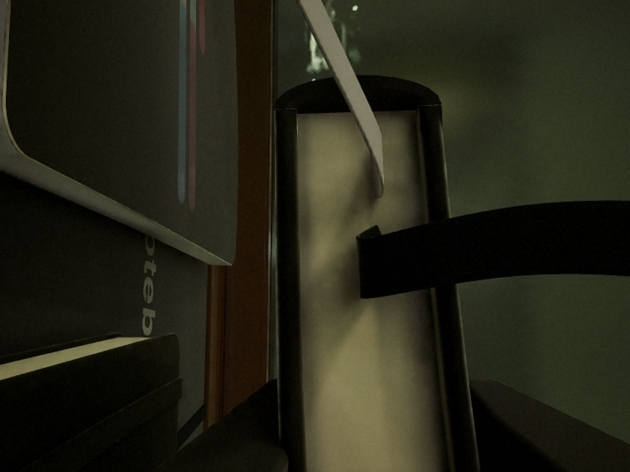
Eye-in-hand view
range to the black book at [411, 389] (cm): 5.3
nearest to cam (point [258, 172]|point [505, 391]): point [505, 391]
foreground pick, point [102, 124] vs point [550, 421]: point [550, 421]
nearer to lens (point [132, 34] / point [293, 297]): point [293, 297]
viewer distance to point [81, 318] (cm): 14.9
